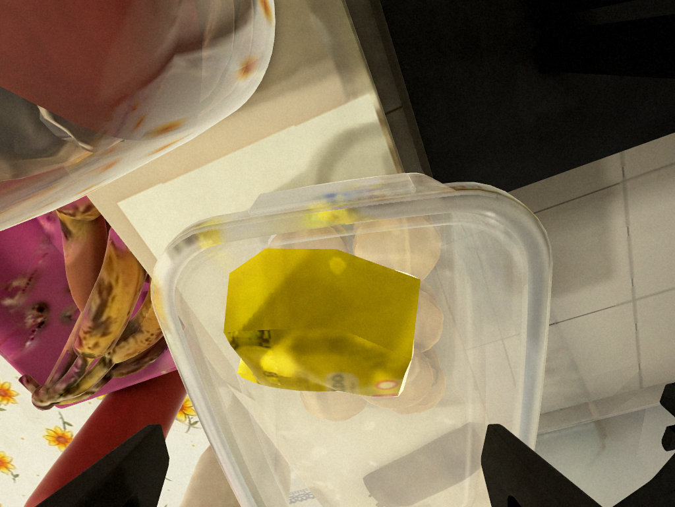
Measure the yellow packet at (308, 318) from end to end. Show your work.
Actual size ~ 5.6 cm
Endpoints: (225, 311), (414, 329)
Apparent size = sqrt((414 - 225)**2 + (329 - 311)**2) = 190 px
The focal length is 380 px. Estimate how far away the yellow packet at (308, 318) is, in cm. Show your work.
Distance from the camera = focal length * actual size / apparent size = 380 * 5.6 / 190 = 11.2 cm
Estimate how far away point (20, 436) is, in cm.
52.9
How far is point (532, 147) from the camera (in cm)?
83.4
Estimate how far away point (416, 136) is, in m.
0.918
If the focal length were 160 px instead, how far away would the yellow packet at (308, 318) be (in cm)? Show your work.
Distance from the camera = focal length * actual size / apparent size = 160 * 5.6 / 190 = 4.7 cm
